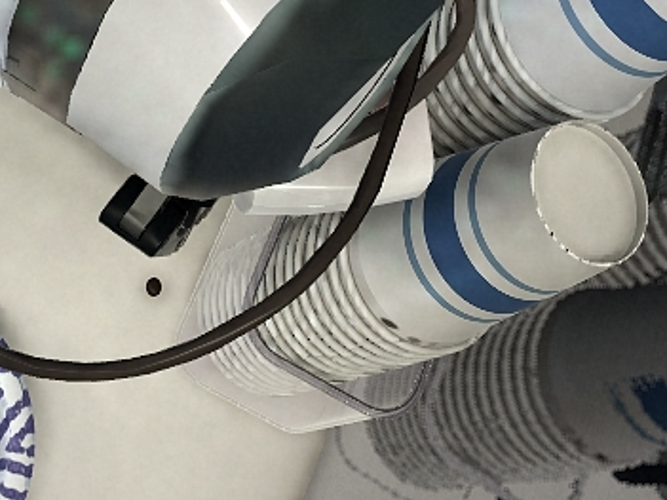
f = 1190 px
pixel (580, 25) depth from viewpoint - 47.5 centimeters
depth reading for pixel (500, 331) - 56.8 centimeters
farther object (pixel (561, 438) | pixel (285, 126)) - pixel (561, 438)
